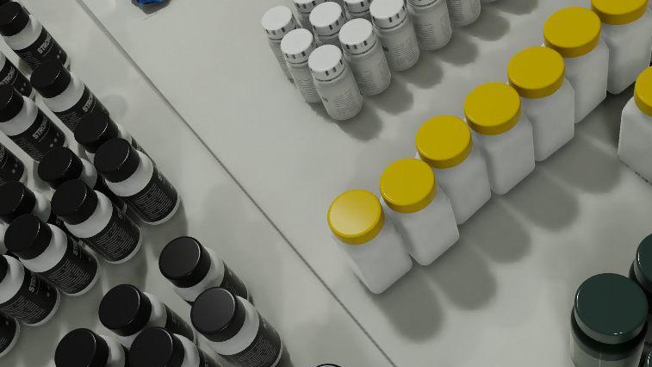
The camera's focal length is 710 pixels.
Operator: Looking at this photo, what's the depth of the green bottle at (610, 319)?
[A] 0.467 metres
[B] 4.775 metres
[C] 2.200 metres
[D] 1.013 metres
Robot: [A]
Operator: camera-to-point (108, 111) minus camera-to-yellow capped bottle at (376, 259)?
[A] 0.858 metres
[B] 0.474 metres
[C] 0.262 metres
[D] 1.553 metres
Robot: [C]
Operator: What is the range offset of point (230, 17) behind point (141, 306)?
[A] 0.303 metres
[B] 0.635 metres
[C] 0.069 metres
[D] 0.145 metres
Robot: [A]
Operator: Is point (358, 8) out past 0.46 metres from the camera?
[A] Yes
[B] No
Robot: [A]
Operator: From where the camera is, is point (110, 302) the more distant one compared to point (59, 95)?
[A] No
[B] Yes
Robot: [A]
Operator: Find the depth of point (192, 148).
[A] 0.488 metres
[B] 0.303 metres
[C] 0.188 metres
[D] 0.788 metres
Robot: [D]
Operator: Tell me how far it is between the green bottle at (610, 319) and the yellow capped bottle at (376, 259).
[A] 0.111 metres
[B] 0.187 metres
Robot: [B]
